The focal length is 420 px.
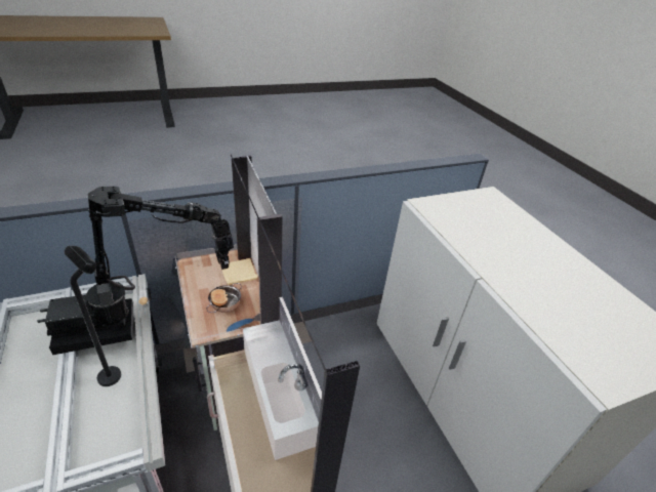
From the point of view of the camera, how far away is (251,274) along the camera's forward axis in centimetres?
144.1

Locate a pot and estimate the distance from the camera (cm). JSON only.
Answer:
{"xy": [227, 306], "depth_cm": 132.4}

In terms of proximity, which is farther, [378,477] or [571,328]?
[378,477]

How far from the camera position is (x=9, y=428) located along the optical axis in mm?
1024

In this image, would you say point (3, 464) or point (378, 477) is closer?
point (3, 464)

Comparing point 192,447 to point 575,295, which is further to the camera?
point 192,447

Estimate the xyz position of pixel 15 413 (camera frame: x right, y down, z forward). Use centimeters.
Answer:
(-77.5, 41.6, 105.5)

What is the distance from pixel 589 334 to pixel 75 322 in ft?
4.452

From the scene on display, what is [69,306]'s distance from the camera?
1164mm

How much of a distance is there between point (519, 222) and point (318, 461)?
106.4 centimetres

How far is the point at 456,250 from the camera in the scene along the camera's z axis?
133.5 centimetres

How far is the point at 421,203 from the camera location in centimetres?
154.6

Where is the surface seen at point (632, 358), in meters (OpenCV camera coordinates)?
(0.748, 0.275, 1.042)

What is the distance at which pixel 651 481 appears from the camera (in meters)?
1.521

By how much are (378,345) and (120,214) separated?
49.86 inches

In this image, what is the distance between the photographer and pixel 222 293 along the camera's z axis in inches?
52.28

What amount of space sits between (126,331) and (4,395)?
0.317 meters

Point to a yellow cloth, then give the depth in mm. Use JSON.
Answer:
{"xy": [243, 267], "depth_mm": 1470}

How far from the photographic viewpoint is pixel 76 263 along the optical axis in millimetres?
899
